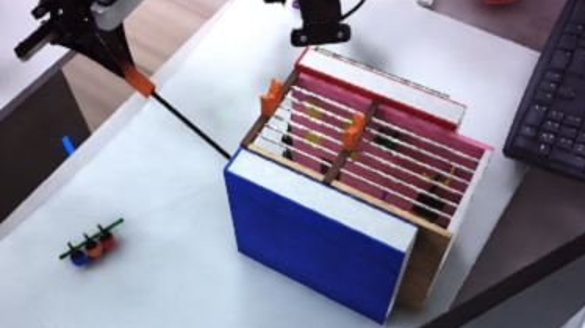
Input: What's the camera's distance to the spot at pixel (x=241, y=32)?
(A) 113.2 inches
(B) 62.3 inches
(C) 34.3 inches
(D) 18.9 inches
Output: C
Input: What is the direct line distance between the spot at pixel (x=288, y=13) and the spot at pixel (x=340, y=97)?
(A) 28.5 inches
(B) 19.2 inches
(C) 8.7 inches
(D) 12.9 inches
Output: D
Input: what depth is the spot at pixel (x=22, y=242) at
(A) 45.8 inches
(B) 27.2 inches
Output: B
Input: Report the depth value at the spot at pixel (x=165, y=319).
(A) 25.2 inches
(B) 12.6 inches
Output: A
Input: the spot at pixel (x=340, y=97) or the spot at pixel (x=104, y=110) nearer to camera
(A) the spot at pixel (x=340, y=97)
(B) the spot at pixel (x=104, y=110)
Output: A
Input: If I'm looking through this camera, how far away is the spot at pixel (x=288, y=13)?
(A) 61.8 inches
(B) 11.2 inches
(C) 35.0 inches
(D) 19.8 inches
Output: C
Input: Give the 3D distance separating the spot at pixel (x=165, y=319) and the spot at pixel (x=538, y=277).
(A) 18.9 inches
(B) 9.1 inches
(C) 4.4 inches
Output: A
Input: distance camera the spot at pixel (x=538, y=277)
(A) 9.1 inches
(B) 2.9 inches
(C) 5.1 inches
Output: A
